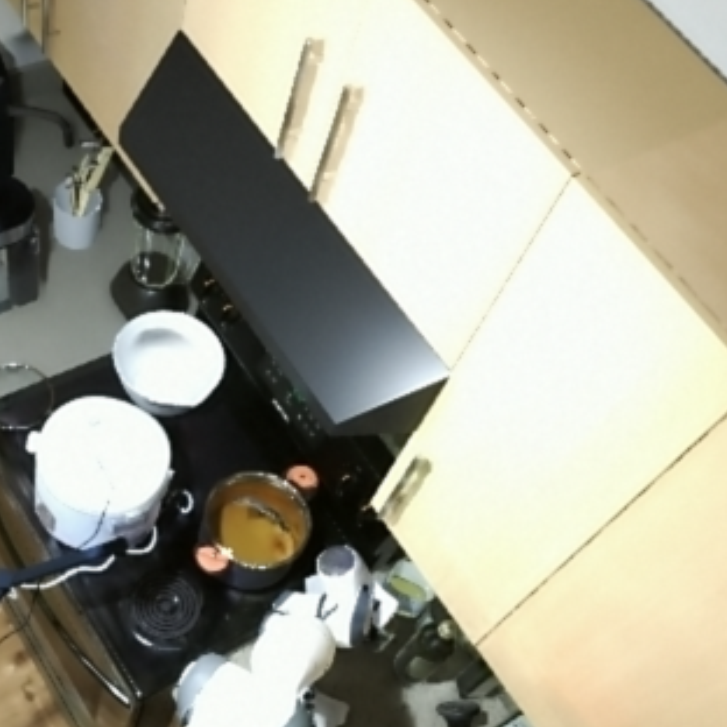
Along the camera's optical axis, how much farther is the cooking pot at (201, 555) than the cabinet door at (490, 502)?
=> 0.54 m.
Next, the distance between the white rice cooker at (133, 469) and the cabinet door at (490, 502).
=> 0.80 m.
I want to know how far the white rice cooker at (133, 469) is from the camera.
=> 1.99 m.
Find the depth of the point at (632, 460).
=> 1.24 m.
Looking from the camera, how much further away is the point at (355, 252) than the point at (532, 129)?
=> 0.34 m.
